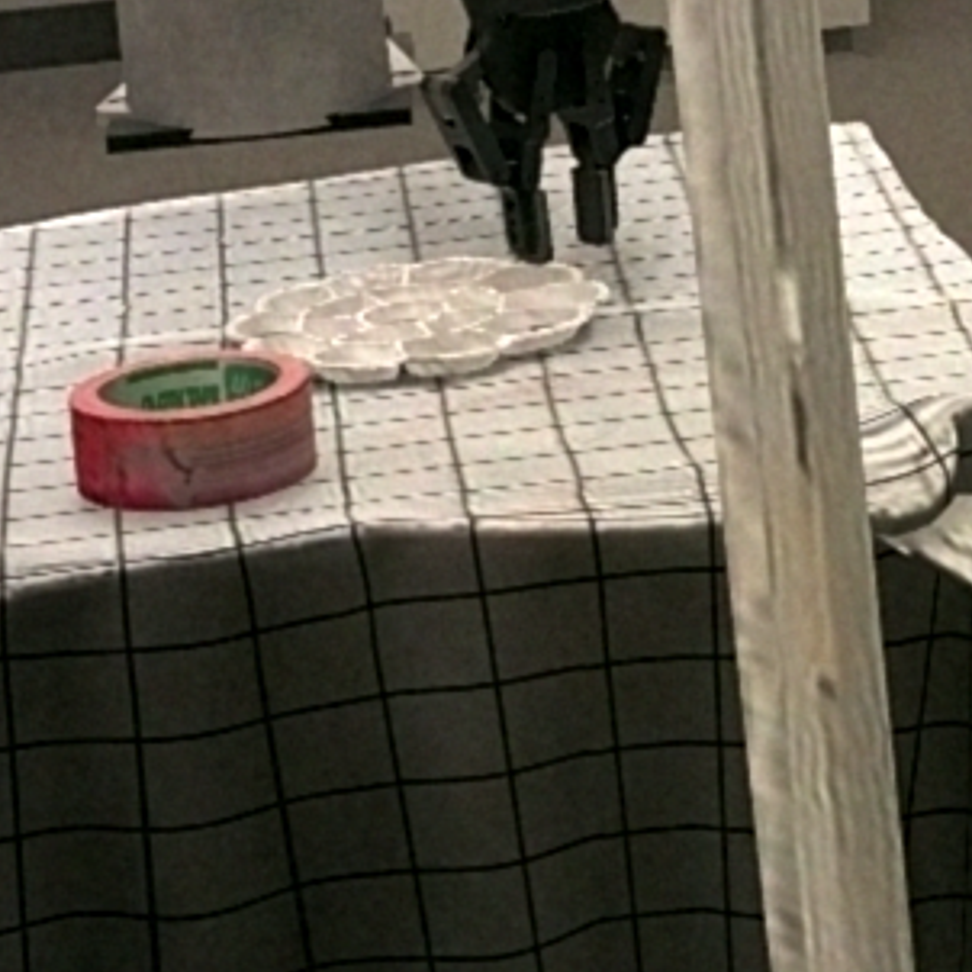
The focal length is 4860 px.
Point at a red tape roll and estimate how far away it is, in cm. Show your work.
Pixel: (162, 426)
Opposite edges: (71, 442), (314, 420)
Apparent size = sqrt((314 - 71)**2 + (442 - 420)**2) = 244 px
Physical size ~ 10.4 cm
Distance from the camera = focal length * physical size / apparent size = 4860 * 10.4 / 244 = 207.1 cm
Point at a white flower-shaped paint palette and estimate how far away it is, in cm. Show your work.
Pixel: (442, 291)
Opposite edges: (228, 339), (604, 300)
Apparent size = sqrt((604 - 228)**2 + (339 - 300)**2) = 378 px
Physical size ~ 17.7 cm
Distance from the camera = focal length * physical size / apparent size = 4860 * 17.7 / 378 = 227.6 cm
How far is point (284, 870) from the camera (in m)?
2.059
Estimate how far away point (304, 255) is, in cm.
246.1
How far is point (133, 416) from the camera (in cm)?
206.0
